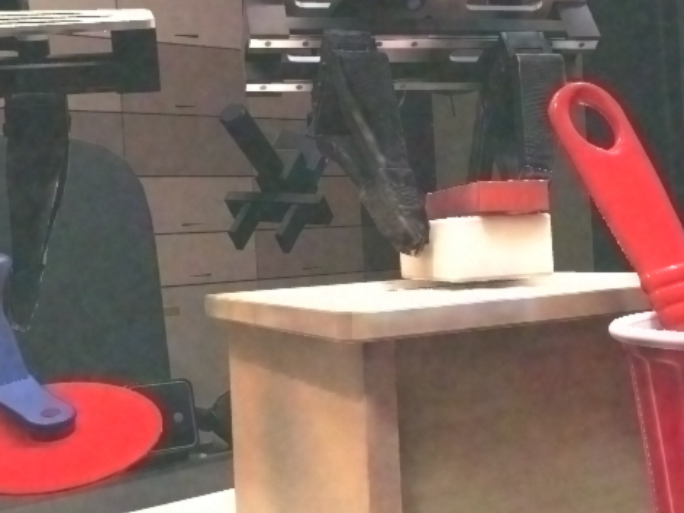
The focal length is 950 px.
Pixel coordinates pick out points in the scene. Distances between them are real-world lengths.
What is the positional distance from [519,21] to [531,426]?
0.606ft

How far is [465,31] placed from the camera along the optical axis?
38.9 centimetres

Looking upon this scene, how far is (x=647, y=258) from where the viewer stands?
25.2 centimetres

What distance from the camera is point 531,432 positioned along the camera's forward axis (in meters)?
0.294

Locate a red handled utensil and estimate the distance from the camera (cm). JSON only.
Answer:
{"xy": [641, 238], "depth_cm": 25.5}

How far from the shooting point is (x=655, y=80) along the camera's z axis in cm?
106.8

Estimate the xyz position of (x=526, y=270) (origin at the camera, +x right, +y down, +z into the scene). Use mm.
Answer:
(64, 5, 324)

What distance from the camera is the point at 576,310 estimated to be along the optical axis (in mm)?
286

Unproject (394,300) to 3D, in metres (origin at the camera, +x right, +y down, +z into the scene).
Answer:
(0.016, 0.013, 0.285)

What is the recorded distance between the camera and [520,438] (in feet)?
0.960

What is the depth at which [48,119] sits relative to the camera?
33.3 cm

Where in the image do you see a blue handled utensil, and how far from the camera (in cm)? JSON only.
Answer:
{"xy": [64, 448], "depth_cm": 25.7}

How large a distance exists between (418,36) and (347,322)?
0.168m

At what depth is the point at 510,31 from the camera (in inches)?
15.45

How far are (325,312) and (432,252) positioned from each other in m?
0.083
